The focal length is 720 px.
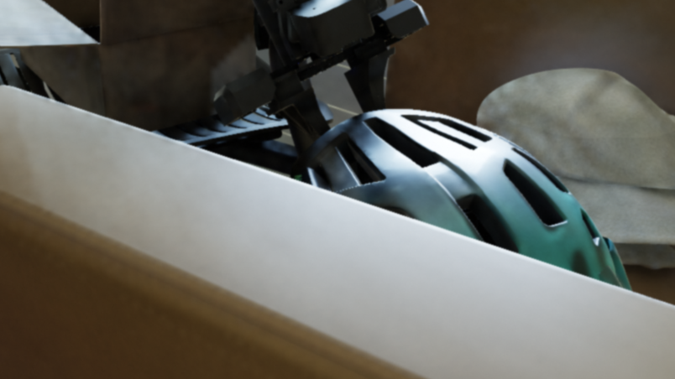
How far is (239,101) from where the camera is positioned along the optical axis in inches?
21.62

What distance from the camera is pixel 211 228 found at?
32.0 centimetres

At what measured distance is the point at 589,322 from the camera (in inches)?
10.67

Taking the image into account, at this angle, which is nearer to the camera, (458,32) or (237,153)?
(458,32)

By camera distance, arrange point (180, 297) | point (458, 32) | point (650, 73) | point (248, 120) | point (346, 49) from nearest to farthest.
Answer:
1. point (180, 297)
2. point (346, 49)
3. point (650, 73)
4. point (458, 32)
5. point (248, 120)

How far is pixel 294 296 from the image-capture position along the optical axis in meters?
0.282

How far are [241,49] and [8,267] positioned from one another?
64.0 cm

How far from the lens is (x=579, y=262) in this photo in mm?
449

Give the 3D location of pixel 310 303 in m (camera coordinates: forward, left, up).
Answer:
(0.278, 0.011, -0.045)

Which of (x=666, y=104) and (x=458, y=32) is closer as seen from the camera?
(x=666, y=104)

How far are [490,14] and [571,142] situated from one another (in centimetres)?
22.0

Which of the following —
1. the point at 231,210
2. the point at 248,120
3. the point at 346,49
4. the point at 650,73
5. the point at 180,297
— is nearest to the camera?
the point at 180,297

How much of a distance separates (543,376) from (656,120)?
0.549 metres

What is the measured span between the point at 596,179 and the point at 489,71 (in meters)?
0.241

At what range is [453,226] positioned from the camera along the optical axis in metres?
0.445

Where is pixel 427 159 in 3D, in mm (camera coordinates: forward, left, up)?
(515, -64, 21)

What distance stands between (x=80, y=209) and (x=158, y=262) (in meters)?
0.059

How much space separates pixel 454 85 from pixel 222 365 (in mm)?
699

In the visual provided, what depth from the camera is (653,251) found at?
680 millimetres

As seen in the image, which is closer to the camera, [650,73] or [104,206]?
[104,206]

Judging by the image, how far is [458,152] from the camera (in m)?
0.502

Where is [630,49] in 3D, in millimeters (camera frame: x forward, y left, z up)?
(797, -320, 153)

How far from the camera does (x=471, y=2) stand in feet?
2.849
